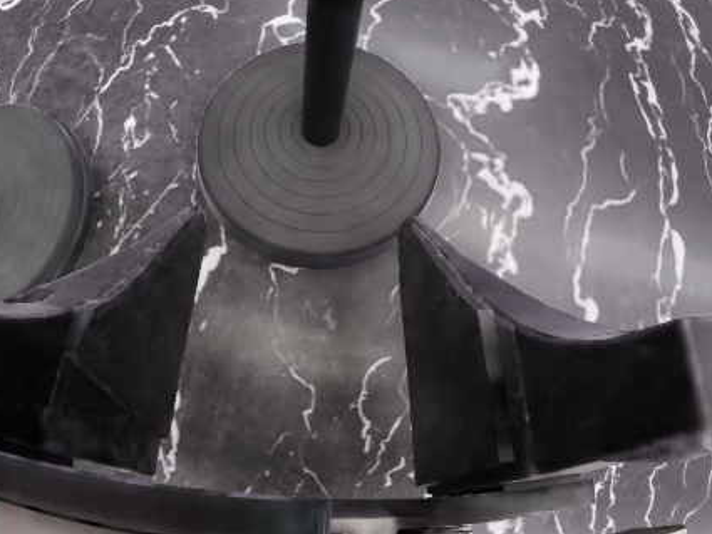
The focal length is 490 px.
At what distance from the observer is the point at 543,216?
223mm

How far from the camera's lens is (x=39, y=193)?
17.8 cm

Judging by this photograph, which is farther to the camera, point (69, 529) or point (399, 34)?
point (399, 34)

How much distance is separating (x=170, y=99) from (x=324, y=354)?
142 mm

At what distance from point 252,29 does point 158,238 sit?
17.1 cm

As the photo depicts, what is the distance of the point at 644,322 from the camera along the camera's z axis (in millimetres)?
216

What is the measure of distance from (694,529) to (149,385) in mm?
272

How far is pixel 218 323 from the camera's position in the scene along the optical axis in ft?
0.640

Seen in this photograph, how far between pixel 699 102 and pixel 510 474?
0.307m

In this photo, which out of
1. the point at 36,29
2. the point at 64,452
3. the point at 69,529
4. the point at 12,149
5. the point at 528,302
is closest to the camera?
the point at 69,529

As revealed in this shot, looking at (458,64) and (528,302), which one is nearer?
(528,302)

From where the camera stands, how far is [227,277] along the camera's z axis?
0.200m

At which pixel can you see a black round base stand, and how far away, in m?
[339,186], 0.195 m

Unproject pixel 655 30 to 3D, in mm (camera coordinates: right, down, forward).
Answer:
(214, -153, 268)

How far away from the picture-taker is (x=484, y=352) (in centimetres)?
8.0

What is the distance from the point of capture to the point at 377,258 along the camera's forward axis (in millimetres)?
209

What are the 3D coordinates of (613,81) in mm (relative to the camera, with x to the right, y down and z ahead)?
(157, -104, 250)

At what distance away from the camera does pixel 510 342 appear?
0.076 meters
